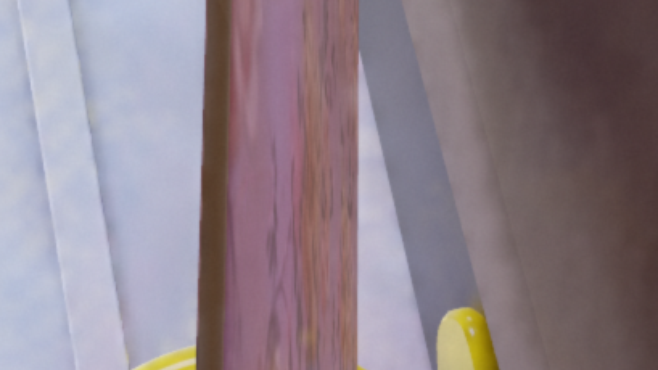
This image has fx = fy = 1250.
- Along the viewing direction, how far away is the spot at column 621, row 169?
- About 39.1 cm
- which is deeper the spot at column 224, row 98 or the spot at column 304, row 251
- The spot at column 304, row 251
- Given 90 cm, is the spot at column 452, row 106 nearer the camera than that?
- Yes
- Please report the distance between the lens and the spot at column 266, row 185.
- About 13.3 cm
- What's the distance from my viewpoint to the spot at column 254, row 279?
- About 12.2 cm
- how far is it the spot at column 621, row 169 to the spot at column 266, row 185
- About 27.6 cm
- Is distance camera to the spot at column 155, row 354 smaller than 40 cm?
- No
